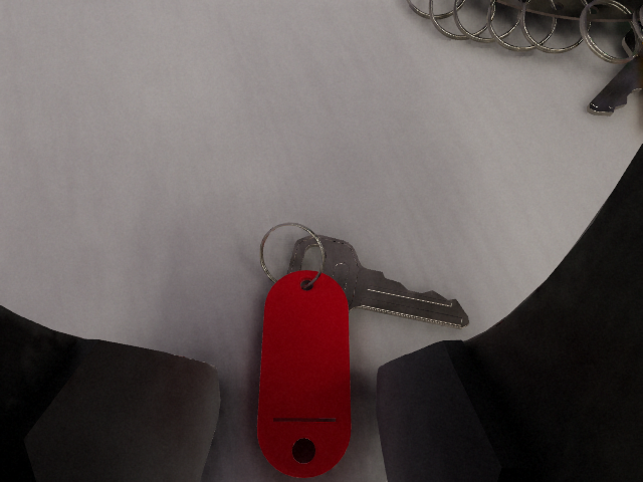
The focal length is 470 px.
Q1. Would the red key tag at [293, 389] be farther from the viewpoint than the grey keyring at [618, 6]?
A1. No.

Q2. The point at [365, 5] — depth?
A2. 17.6 cm.

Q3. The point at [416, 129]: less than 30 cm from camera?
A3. Yes.

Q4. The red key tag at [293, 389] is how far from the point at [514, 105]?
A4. 11.4 cm.

